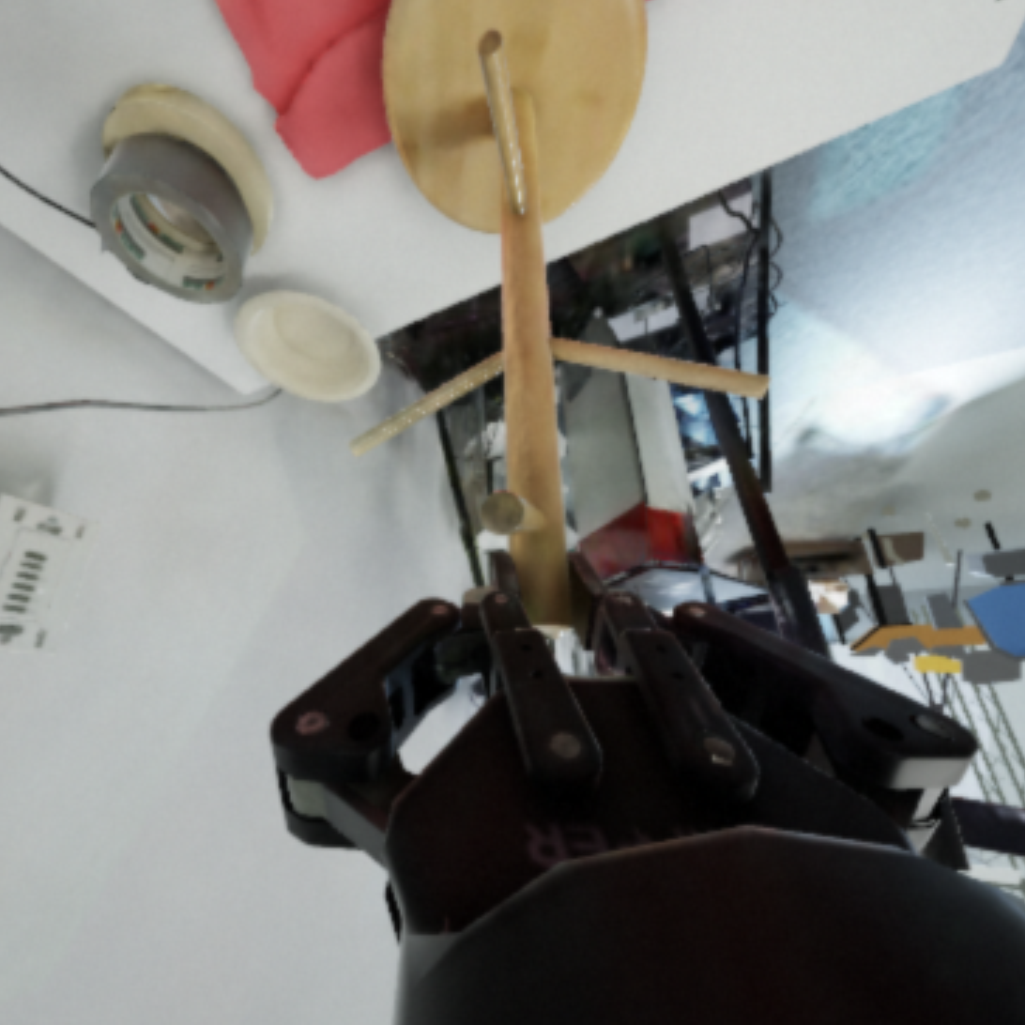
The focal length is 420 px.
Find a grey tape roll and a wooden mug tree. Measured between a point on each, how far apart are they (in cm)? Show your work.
Grey tape roll: pixel (147, 164), depth: about 29.3 cm
Wooden mug tree: pixel (485, 119), depth: about 27.9 cm
Gap across the image: about 23.6 cm
Depth gap = 29.3 - 27.9 = 1.4 cm
Straight-line distance = sqrt(gap across the image^2 + depth gap^2) = sqrt(23.6^2 + 1.4^2) = 23.6 cm
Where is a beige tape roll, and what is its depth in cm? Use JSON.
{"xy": [170, 119], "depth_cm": 30.0}
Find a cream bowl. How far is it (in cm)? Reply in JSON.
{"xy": [311, 336], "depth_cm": 50.4}
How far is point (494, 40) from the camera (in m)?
0.142
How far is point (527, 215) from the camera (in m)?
0.221
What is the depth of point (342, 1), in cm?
26.0
